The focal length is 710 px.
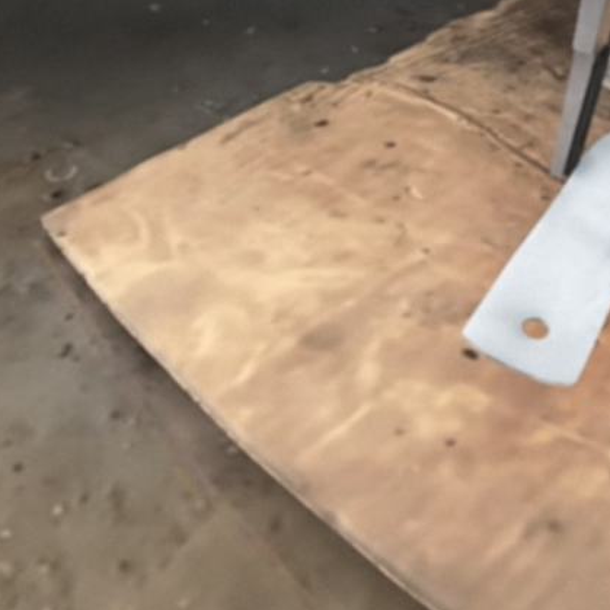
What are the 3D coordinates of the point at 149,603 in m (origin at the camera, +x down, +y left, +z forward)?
(0.096, 0.053, 0.215)

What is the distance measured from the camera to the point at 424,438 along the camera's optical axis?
0.713 ft

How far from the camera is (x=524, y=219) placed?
0.288m

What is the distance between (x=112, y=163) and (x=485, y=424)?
234mm

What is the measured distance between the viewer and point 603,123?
339 millimetres

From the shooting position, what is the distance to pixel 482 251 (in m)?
0.276

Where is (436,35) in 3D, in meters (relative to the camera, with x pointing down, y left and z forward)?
(-0.170, -0.079, 0.420)

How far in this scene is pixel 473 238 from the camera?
28.2 centimetres

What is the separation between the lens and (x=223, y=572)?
220 mm

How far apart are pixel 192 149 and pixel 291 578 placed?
0.216 meters

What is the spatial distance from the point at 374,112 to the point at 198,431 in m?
0.187

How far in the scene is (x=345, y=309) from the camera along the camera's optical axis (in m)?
0.256

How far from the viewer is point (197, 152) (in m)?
0.346

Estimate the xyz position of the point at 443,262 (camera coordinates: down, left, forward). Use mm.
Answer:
(-16, -53, 271)

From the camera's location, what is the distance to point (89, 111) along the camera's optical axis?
0.390 m
